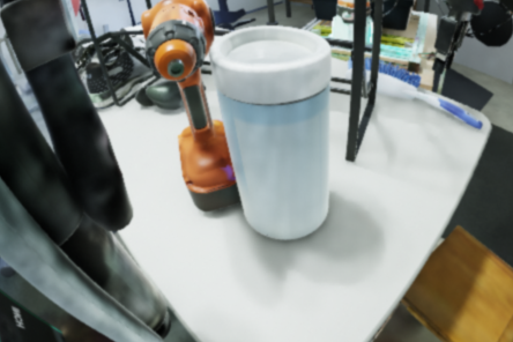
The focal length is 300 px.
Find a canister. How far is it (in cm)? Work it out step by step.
Pixel: (298, 186)
Edges: (232, 165), (329, 159)
Apparent span = √((329 − 232)² + (165 − 159)²) = 97 px
Actual span ≈ 9.8 cm
Depth = focal length × actual span ÷ apparent span = 300 × 9.8 ÷ 97 = 30.3 cm
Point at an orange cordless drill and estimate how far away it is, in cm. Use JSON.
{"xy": [207, 172], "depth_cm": 35.7}
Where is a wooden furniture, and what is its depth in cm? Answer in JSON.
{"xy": [487, 307], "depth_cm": 48.4}
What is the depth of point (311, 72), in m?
0.23
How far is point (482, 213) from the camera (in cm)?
126.6
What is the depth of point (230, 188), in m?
0.37
